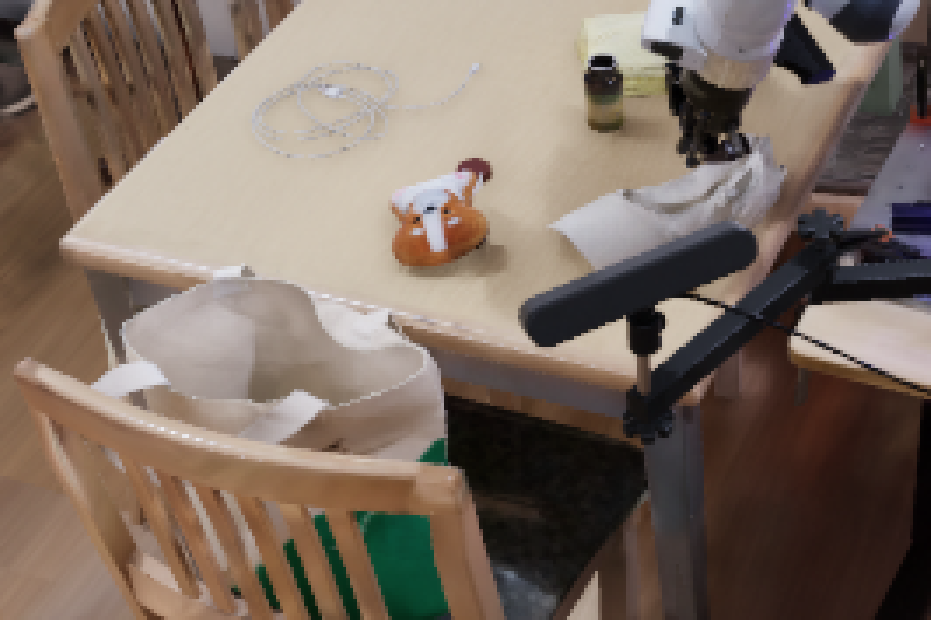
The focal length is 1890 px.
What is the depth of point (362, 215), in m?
2.147
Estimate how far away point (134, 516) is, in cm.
282.7
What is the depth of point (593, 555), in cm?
220.9
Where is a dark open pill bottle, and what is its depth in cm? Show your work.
Pixel: (607, 106)
Opposite edges: (605, 53), (605, 132)
Size in pixels = 132 - 53 = 79 px
Real size ≈ 9.3 cm
Depth = focal length · real size / size in pixels = 1890 · 9.3 / 79 = 222.5 cm
